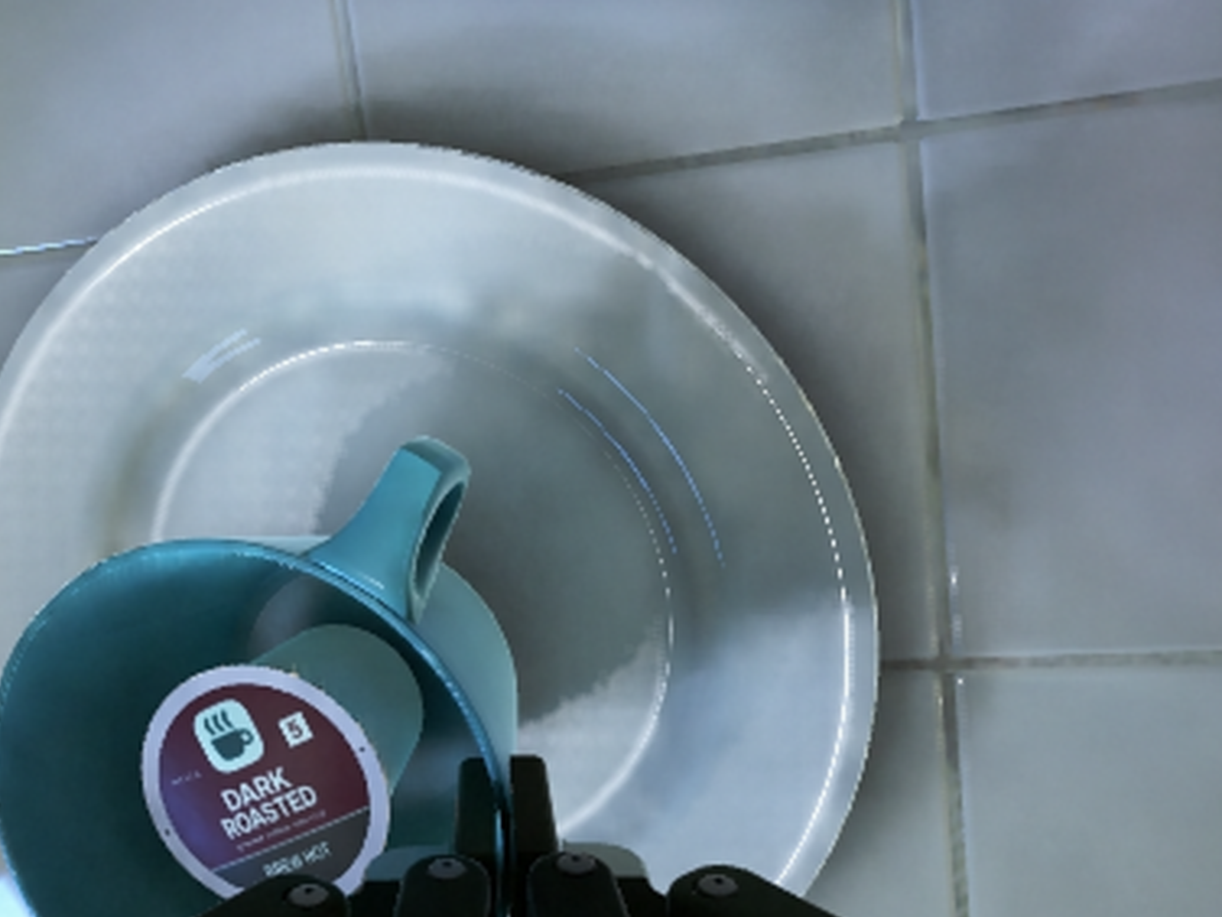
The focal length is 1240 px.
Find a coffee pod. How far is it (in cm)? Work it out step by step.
Pixel: (277, 739)
Edge pixels: (143, 760), (406, 760)
Size in the image = 406 - 143 = 263 px
Actual size ~ 5.0 cm
Distance = focal length * actual size / size in the image = 1240 * 5.0 / 263 = 23.6 cm
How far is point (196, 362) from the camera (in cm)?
27.8
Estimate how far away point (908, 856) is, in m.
0.274
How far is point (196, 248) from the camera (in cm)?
26.5
